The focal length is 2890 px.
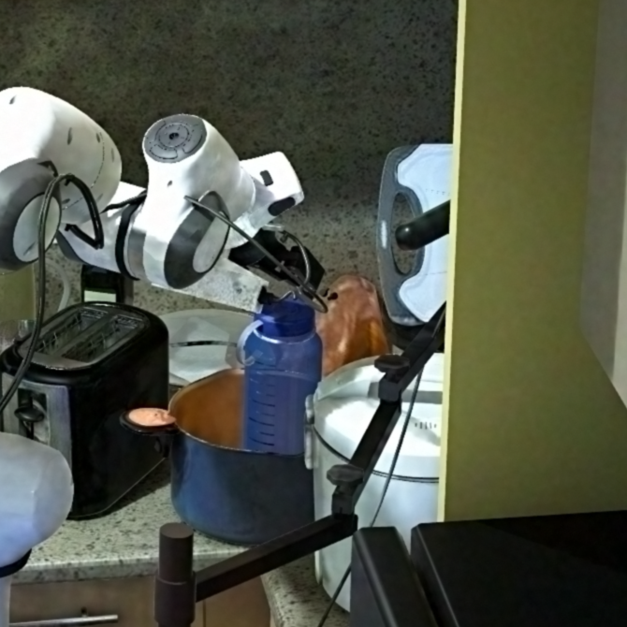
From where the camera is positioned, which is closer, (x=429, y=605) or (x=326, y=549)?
(x=429, y=605)

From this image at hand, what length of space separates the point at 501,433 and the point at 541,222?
153 millimetres

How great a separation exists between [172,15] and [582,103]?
79.46 inches

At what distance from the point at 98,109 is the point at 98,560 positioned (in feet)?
2.290

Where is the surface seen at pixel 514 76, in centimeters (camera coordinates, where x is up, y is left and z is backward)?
(14.9, -12.6, -181.6)

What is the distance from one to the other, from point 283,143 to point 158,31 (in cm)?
23.6

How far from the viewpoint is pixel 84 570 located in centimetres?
342.6

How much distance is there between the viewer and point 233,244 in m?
3.193

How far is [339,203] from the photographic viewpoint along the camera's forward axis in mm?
3953

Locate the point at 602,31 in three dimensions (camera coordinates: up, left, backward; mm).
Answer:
(176, -180, -1800)

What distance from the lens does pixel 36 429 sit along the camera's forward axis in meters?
3.463

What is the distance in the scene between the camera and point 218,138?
308.9 centimetres

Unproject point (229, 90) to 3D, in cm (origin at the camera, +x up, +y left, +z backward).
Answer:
(29.8, 11.2, -385.8)

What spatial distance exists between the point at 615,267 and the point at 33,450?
3.906ft

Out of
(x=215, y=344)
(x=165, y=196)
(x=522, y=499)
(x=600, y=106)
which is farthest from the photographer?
(x=215, y=344)

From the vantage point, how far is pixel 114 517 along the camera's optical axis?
11.545 feet

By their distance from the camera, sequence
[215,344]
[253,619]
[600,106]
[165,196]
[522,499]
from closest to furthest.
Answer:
[600,106] < [522,499] < [165,196] < [253,619] < [215,344]

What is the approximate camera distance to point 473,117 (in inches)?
71.79

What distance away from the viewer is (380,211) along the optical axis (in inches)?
144.59

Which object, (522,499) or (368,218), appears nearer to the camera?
(522,499)

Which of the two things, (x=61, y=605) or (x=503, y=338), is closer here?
(x=503, y=338)

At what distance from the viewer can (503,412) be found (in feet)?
6.284

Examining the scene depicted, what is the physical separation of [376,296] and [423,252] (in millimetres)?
333
